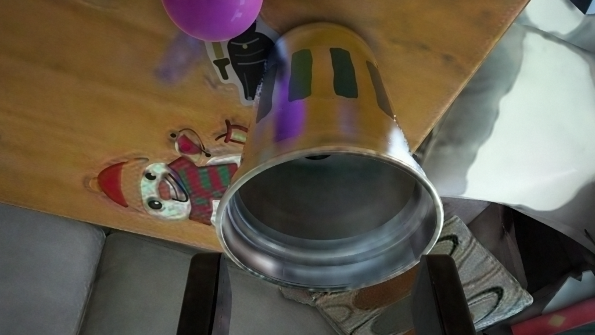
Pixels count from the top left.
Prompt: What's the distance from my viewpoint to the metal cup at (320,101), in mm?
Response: ~202 millimeters

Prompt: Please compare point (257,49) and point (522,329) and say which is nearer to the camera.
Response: point (257,49)

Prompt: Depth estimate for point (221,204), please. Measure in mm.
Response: ~190 millimeters

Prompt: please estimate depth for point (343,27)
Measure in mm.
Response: ~265 millimeters

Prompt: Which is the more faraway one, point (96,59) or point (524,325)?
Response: point (524,325)

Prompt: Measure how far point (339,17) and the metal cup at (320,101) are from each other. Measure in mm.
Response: ~86 millimeters

